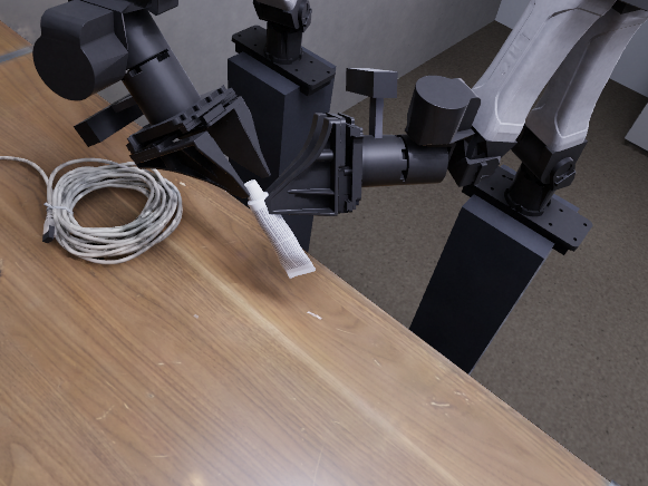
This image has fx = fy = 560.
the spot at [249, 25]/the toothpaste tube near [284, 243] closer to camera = toothpaste tube near [284, 243]
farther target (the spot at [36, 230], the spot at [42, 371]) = spot at [36, 230]
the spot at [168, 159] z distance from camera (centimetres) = 57
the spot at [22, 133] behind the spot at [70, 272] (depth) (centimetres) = 14
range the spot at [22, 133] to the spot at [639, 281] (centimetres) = 194
